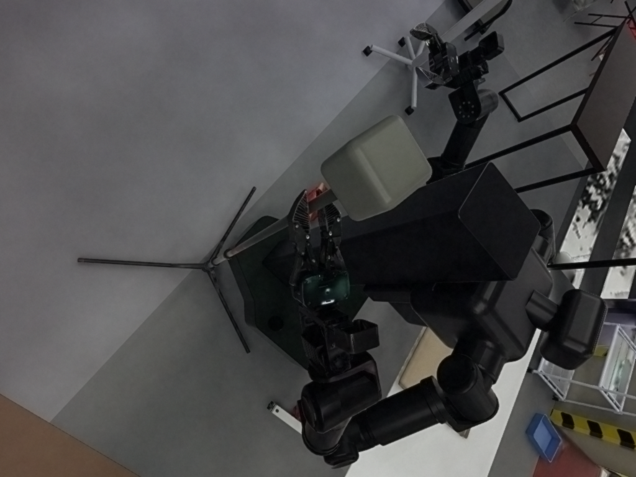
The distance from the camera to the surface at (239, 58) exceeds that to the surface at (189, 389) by thirty-five centimetres.
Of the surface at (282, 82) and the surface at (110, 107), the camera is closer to the surface at (110, 107).
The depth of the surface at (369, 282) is one hundred three centimetres.
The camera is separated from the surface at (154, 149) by one hundred seventy-six centimetres.
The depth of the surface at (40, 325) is one hundred forty-six centimetres.
